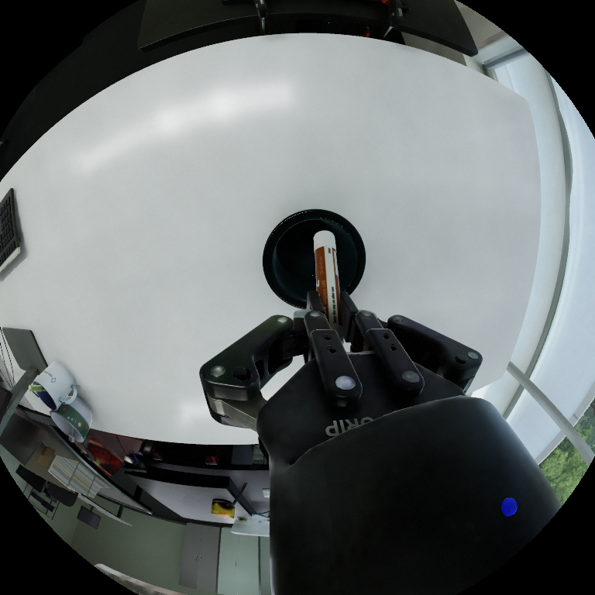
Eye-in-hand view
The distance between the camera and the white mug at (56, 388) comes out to 31.3 cm.
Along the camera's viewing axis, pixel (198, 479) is 65.1 cm out.
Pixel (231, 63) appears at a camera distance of 19.6 cm.
